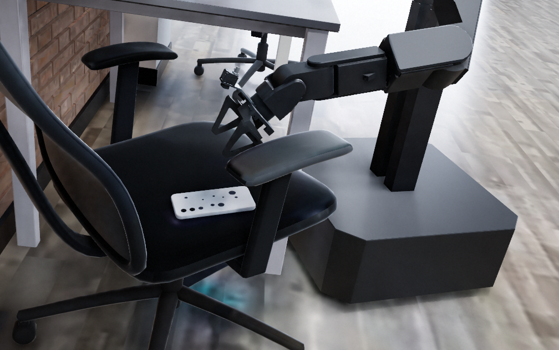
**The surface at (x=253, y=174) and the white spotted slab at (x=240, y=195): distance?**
~0.27m

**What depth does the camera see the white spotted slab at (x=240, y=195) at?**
~1.27m

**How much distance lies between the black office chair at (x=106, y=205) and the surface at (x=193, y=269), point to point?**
~0.19m

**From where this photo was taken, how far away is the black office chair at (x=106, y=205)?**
~1.05m

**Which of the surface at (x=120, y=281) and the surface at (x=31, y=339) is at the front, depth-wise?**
the surface at (x=31, y=339)

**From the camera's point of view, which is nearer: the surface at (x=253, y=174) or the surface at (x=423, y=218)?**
the surface at (x=253, y=174)

